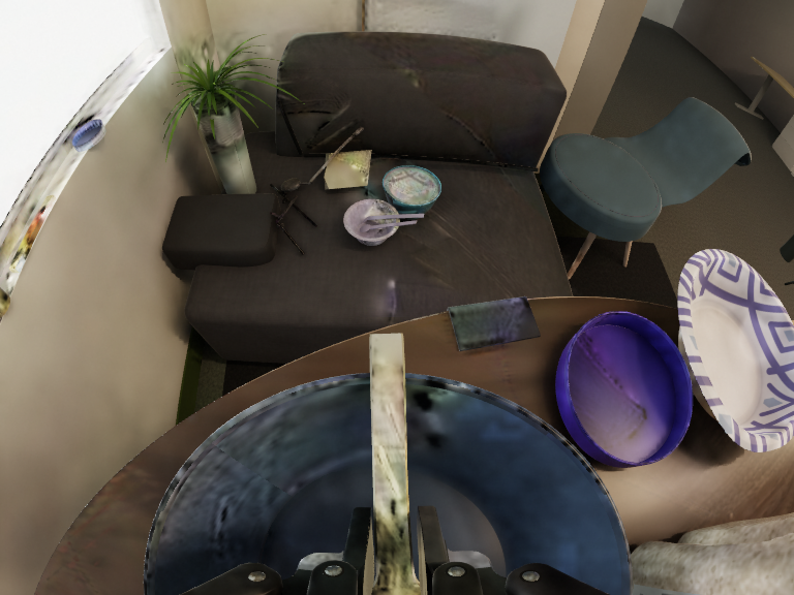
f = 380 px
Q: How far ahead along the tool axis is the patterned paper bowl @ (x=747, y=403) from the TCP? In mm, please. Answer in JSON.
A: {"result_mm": 66}
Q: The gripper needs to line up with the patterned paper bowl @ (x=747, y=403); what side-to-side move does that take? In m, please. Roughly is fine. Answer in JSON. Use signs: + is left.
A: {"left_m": -0.26}
